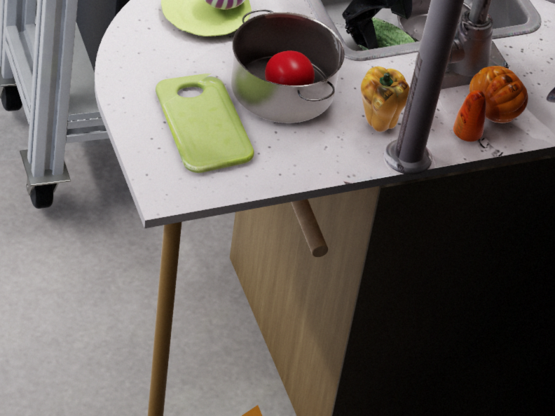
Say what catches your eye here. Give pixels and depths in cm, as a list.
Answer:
- light green cutting board (217,122): 171.1 cm
- orange pumpkin (492,83): 173.2 cm
- orange toy carrot (471,114): 172.0 cm
- yellow bell pepper (384,98): 169.3 cm
- tall silver pot (314,101): 168.6 cm

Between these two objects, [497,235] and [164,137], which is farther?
[497,235]

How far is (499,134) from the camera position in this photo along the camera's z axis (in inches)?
69.07

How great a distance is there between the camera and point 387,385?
196.4 cm

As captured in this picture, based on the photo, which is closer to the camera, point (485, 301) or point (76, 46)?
point (485, 301)

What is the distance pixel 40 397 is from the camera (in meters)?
2.11

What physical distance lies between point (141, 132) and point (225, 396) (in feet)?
1.80

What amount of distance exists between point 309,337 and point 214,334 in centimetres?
21.8

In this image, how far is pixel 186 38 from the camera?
1.81 meters

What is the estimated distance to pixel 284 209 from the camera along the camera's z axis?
203.7 centimetres

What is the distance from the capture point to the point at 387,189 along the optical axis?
67.07 inches

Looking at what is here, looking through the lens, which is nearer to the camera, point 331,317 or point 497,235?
point 497,235

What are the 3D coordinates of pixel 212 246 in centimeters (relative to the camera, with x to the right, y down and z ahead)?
(-8.8, 5.2, 231.9)

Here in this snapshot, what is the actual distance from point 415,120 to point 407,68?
164mm

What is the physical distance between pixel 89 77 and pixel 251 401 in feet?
1.54

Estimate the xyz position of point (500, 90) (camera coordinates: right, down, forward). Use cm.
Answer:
(22.7, -11.9, 173.1)

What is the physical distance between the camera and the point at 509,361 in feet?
6.61

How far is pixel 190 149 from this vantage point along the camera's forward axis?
1.68m
